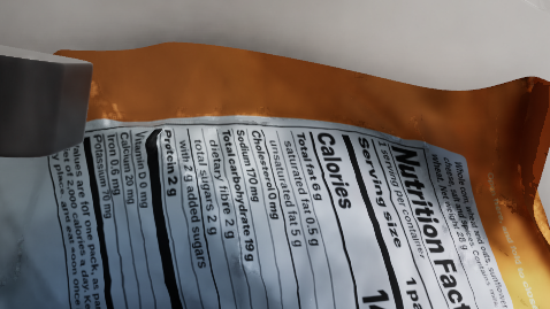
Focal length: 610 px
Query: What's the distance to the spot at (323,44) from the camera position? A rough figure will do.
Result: About 14 cm.
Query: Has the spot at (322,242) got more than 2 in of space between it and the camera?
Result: Yes.
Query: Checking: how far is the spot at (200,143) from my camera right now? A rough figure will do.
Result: About 12 cm.
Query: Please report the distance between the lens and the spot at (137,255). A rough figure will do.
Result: About 12 cm.
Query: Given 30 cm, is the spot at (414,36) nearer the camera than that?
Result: Yes.
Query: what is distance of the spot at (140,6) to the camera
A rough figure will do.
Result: About 14 cm.
